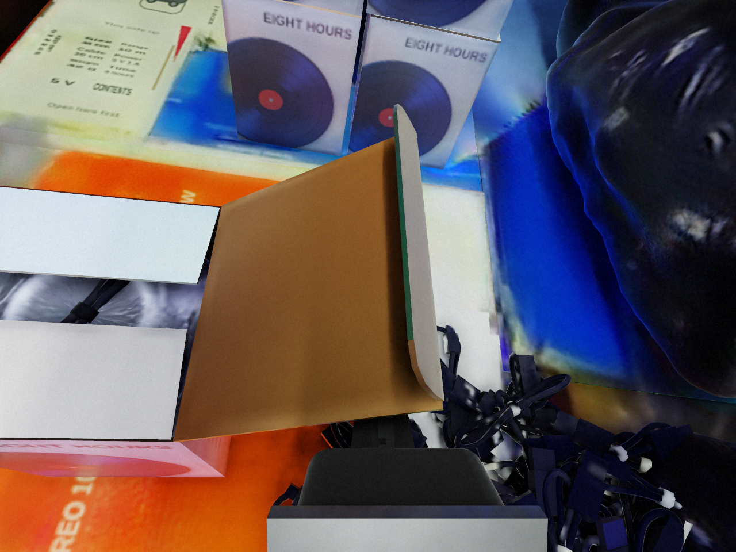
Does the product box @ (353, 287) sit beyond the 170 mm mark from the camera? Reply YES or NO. NO
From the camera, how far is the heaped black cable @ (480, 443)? Approximately 234 mm.
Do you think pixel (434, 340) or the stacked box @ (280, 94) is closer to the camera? Pixel (434, 340), I think.
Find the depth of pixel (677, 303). That's 268 mm.
